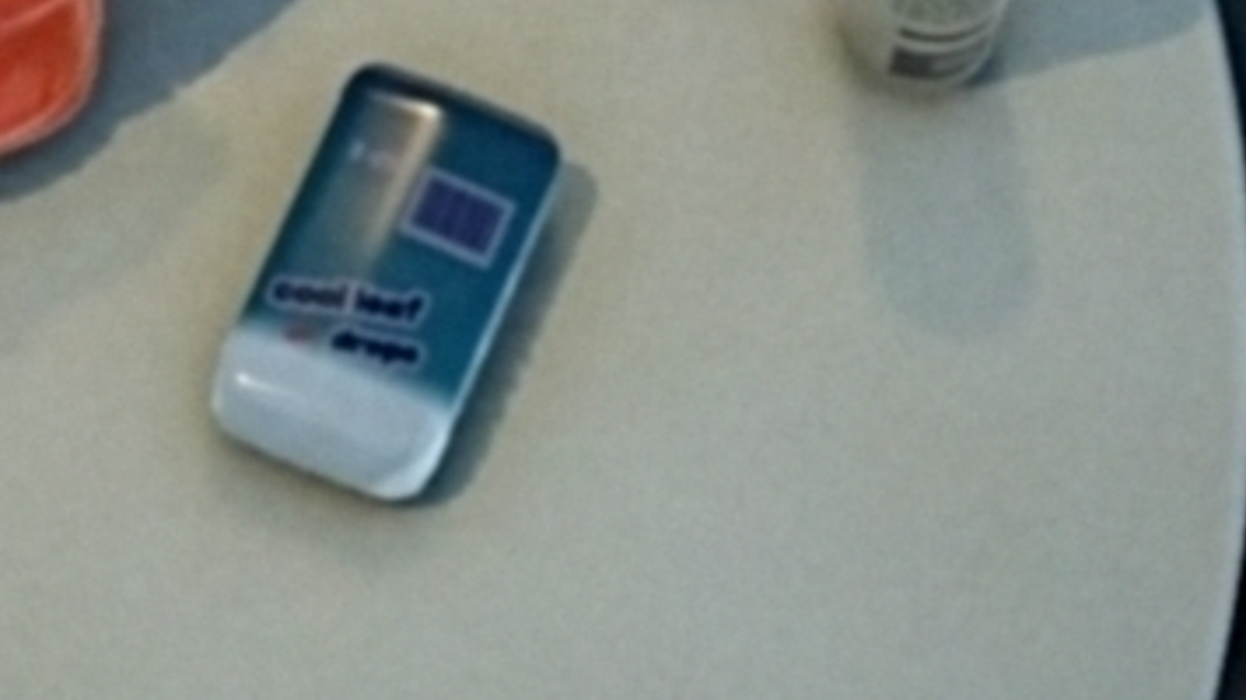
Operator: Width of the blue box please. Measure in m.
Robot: 0.06
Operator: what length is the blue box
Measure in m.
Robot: 0.10
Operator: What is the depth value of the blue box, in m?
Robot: 2.07
